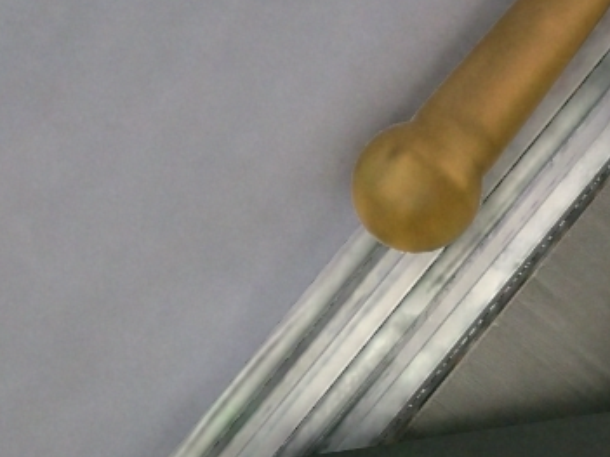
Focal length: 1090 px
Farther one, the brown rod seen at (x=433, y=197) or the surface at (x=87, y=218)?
That would be the brown rod seen at (x=433, y=197).
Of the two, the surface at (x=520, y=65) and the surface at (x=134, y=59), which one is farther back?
Looks like the surface at (x=520, y=65).
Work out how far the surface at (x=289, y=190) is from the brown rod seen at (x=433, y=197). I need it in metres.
My estimate is 0.057 meters.
